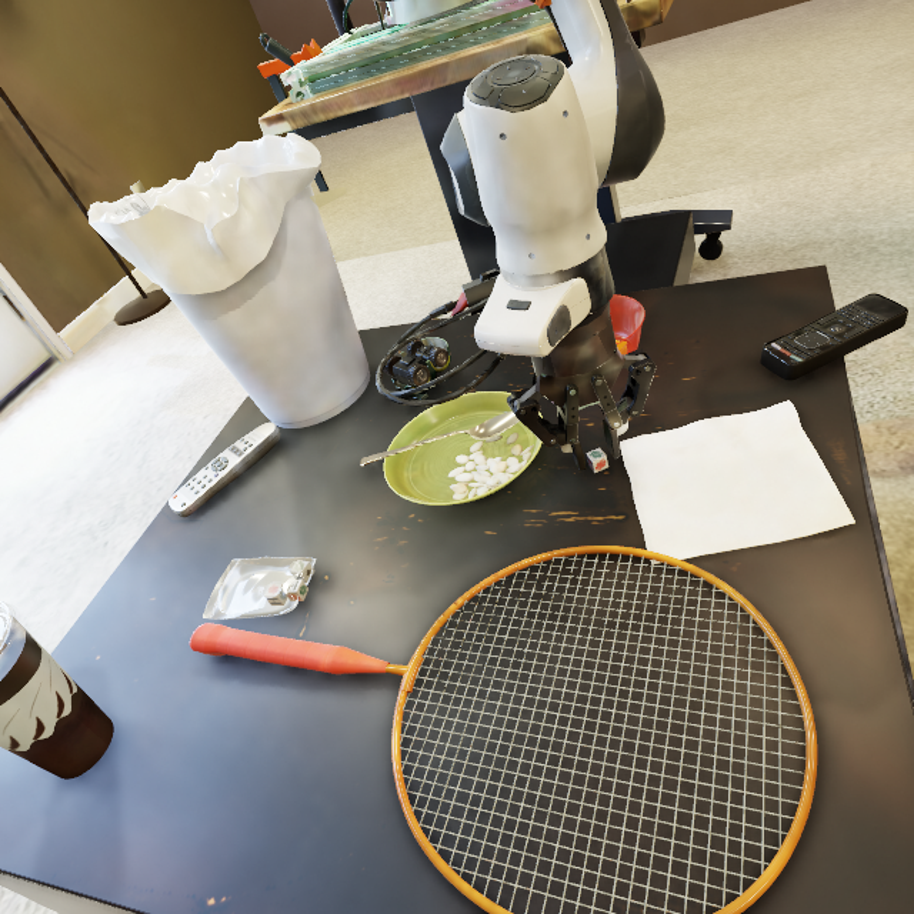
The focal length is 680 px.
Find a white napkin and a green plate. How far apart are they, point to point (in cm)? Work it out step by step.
White napkin: pixel (734, 474), depth ≈ 62.5 cm
Green plate: pixel (412, 480), depth ≈ 76.3 cm
Offset across the image ≈ 30.5 cm
Depth offset = 76.3 − 62.5 = 13.8 cm
Straight-line distance = √(offset across the image² + depth offset²) = √(30.5² + 13.8²) = 33.5 cm
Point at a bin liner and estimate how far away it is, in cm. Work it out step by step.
Pixel: (220, 217)
Edges: (127, 259), (312, 180)
Size in pixels = √((312 − 127)² + (259 − 180)²) = 201 px
True size ≈ 22.2 cm
Depth = focal length × true size / size in pixels = 680 × 22.2 / 201 = 75.1 cm
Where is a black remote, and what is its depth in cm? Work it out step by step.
Pixel: (811, 340)
Edges: (766, 368), (900, 304)
Size in pixels = √((900 − 766)² + (368 − 304)²) = 148 px
True size ≈ 15.0 cm
Depth = focal length × true size / size in pixels = 680 × 15.0 / 148 = 68.9 cm
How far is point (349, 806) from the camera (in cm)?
50.5
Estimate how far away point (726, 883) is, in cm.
39.9
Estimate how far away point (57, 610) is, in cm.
143.4
